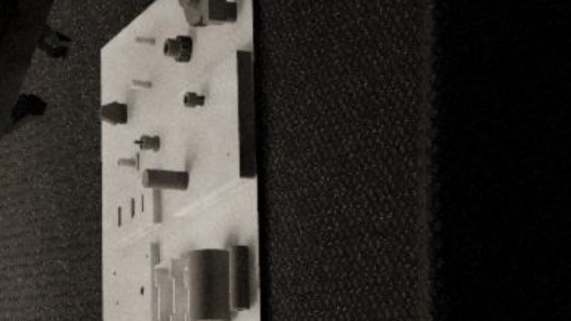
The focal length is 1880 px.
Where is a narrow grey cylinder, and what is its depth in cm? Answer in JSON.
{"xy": [240, 296], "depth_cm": 146.2}
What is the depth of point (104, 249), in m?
1.812
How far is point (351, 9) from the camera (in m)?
1.350
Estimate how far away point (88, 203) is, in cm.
189.3
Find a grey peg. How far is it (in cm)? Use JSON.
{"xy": [181, 179], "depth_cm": 157.1}
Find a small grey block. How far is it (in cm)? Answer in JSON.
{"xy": [219, 11], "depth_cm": 152.6}
